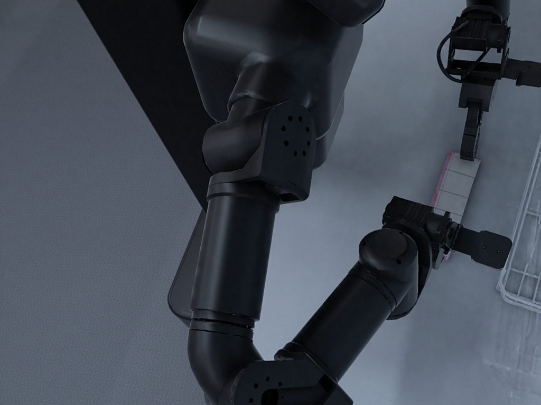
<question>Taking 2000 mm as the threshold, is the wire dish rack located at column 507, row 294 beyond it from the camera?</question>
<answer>no</answer>
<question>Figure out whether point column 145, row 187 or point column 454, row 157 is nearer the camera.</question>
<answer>point column 454, row 157</answer>
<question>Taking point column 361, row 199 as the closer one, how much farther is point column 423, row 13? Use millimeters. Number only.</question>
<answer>218</answer>
